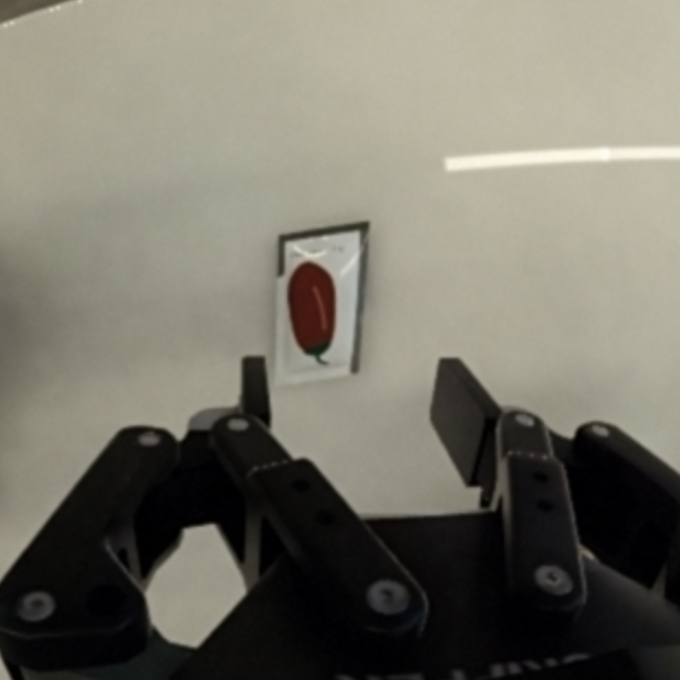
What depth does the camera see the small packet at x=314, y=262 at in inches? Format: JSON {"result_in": 9}
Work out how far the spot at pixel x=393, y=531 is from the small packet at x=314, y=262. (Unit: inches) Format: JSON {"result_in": 6}
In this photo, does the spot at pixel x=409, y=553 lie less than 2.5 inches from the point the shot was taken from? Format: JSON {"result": false}
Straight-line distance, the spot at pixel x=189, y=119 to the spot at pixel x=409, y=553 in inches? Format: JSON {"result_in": 7}
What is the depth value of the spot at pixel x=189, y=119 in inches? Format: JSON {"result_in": 8}
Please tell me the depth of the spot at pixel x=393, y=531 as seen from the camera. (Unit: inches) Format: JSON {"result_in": 4}
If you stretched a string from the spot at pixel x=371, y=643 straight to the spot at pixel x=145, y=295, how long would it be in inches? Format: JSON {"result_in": 7}
